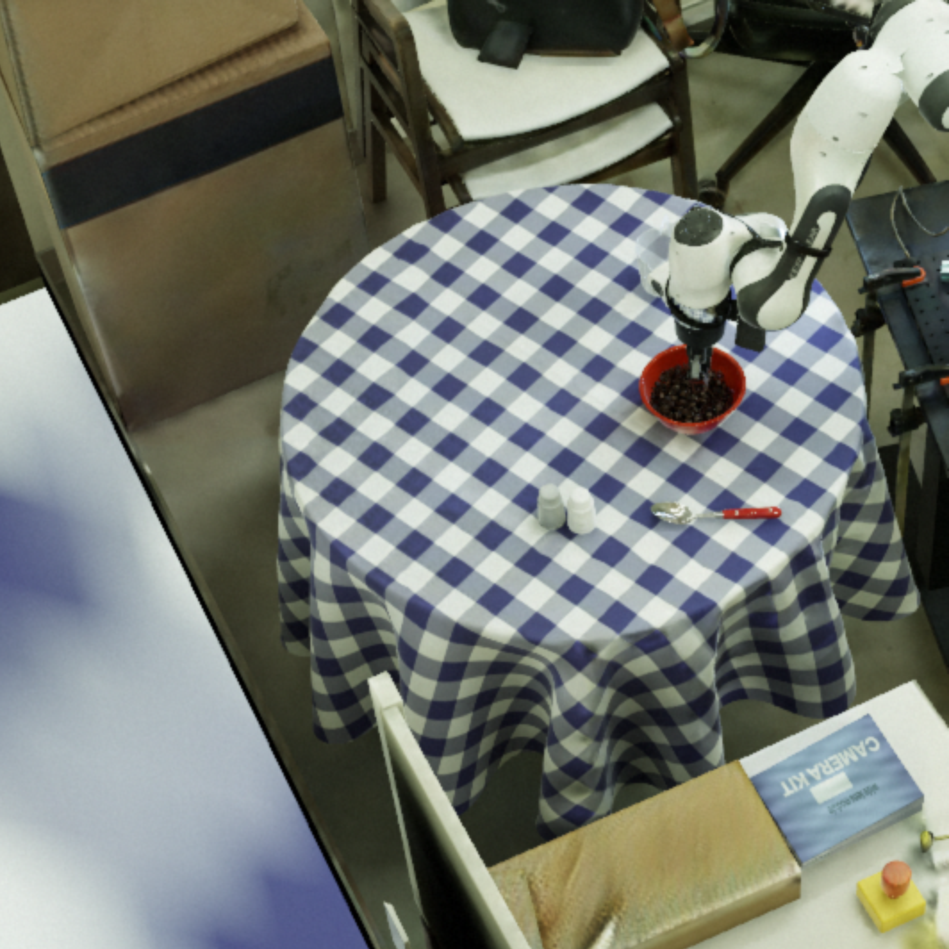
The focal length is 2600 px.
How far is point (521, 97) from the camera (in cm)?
470.6
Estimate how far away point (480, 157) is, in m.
4.77
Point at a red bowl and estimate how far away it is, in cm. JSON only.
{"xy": [732, 377], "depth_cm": 400.7}
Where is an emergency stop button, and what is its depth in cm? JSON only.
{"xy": [885, 899], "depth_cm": 345.9}
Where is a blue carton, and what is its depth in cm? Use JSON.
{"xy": [858, 798], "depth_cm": 351.6}
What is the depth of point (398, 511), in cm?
397.3
